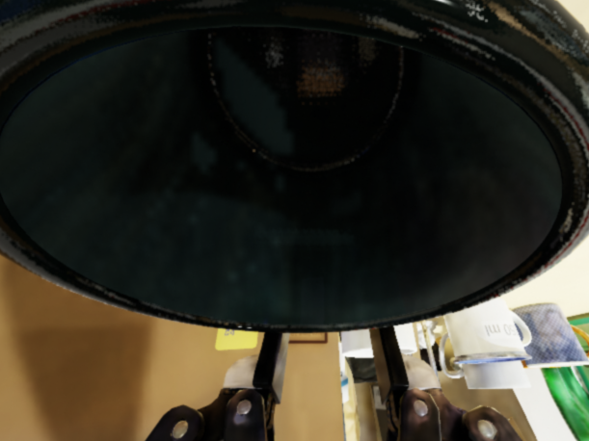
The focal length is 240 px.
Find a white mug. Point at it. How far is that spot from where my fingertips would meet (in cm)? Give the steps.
Where the fingertips would meet: at (329, 310), depth ≈ 12.0 cm
White mug: at (481, 334), depth ≈ 32.8 cm
Forward = object depth - fingertip depth = 32.8 - 12.0 = 20.8 cm
Right of the fingertips ≈ 21.3 cm
Down from the fingertips ≈ 8.7 cm
Straight-line distance = sqrt(forward^2 + right^2 + down^2) = sqrt(20.8^2 + 21.3^2 + 8.7^2) = 31.0 cm
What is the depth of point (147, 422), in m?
0.131
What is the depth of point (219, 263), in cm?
8.9
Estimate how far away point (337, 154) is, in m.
0.126
